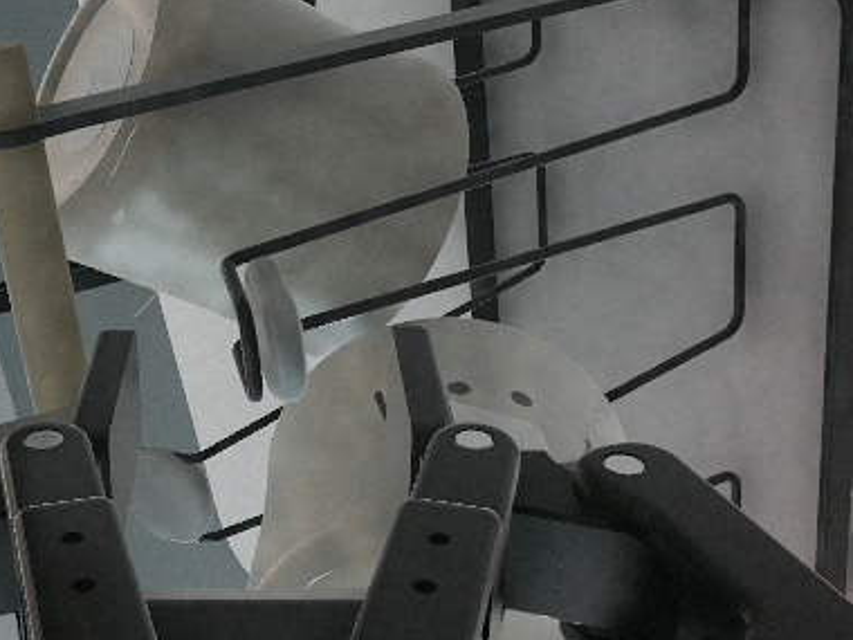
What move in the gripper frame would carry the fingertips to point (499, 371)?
5.2 cm to the right, 3.3 cm down, 6.6 cm forward
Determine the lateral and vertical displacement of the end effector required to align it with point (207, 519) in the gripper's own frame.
1.7 cm to the left, 10.2 cm down
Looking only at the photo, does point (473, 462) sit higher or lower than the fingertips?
lower
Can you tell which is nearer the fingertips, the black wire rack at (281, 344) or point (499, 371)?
the black wire rack at (281, 344)
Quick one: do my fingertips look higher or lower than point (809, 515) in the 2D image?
higher
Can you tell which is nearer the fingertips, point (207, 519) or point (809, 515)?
point (207, 519)
